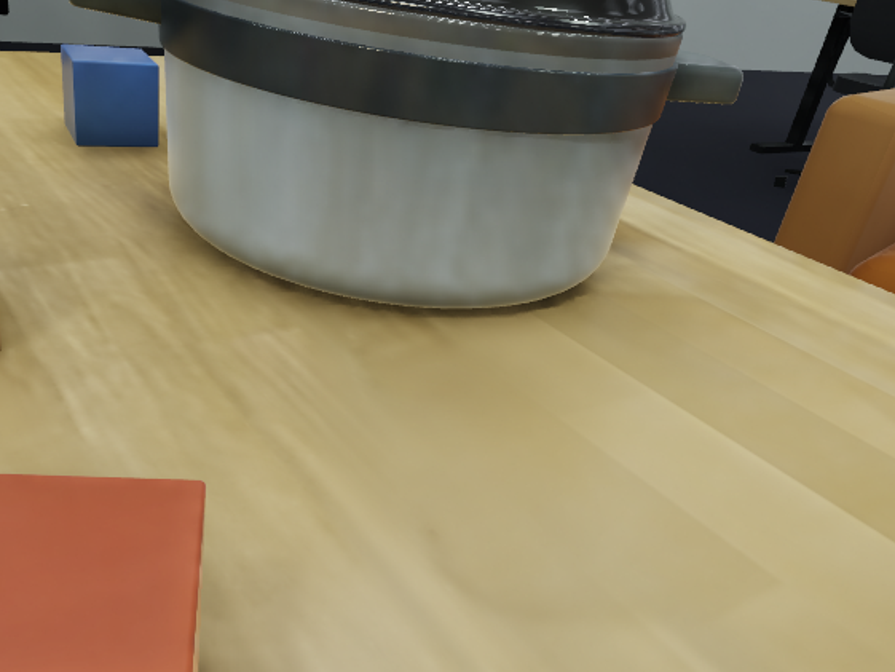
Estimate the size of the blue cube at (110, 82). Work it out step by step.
Actual size ≈ 3.2 cm
Endpoints: (110, 48), (110, 146)
Size in the image = 146 − 48 = 98 px
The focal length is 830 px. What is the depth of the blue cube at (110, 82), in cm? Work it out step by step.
Depth = focal length × actual size ÷ size in the image = 830 × 3.2 ÷ 98 = 27.1 cm
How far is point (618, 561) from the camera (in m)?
0.120
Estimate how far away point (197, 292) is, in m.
0.179
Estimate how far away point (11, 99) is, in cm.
29.4
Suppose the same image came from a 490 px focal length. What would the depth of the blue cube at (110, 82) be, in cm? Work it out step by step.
Depth = focal length × actual size ÷ size in the image = 490 × 3.2 ÷ 98 = 16.0 cm
